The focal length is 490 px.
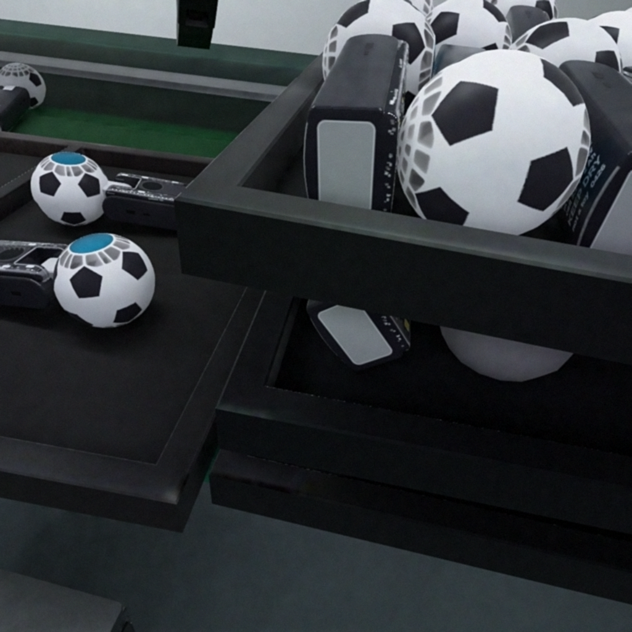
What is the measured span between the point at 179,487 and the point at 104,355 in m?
0.136

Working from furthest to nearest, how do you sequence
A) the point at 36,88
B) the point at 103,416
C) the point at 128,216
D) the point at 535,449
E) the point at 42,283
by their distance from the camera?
1. the point at 36,88
2. the point at 128,216
3. the point at 42,283
4. the point at 103,416
5. the point at 535,449

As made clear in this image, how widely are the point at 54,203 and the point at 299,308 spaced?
0.286 meters

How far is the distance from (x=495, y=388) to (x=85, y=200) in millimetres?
378

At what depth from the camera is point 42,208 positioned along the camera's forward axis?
1.440 ft

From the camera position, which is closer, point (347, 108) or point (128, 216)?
point (347, 108)

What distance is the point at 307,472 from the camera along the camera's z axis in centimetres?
25.1

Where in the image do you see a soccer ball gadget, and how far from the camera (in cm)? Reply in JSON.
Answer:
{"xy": [499, 145], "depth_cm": 15.0}

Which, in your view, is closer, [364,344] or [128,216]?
[364,344]

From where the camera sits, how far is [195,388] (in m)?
0.291

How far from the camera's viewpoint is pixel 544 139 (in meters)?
0.149

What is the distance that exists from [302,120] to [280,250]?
123 millimetres

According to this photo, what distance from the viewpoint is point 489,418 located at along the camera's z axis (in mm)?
218

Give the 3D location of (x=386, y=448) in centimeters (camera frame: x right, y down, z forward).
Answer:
(2.6, 5.0, 18.5)

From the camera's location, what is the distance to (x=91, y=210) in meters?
0.446

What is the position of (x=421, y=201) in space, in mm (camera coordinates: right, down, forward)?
(37, -40, 174)

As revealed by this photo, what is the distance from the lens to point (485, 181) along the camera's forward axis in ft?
0.509

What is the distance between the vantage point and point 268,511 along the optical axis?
0.257 meters
